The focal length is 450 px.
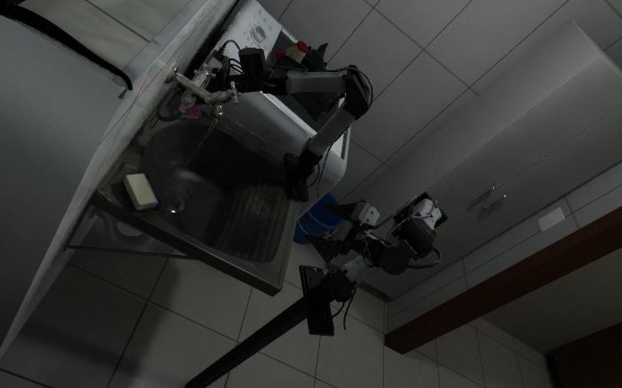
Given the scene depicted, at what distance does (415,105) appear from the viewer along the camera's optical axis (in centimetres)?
231.7

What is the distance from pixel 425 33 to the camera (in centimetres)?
206.5

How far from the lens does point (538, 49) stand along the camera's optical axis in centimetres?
200.3

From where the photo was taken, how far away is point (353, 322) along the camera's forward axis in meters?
2.608

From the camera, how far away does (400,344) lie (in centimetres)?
261.7

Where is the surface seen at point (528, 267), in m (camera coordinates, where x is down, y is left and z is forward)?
(0.341, -1.006, 2.066)

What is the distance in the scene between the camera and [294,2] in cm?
204.8

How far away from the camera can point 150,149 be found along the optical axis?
1.341 meters

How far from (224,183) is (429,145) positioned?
1253mm

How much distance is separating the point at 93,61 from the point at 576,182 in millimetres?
2087

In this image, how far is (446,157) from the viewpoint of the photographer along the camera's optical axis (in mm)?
2180

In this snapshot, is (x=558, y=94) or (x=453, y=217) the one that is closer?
(x=558, y=94)

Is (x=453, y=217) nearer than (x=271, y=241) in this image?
No

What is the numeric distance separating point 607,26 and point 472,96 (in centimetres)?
61.5

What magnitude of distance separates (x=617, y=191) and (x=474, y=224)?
63.6cm

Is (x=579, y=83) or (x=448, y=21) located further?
(x=448, y=21)

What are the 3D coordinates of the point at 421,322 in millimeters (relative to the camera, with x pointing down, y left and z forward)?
(714, -612, 2483)
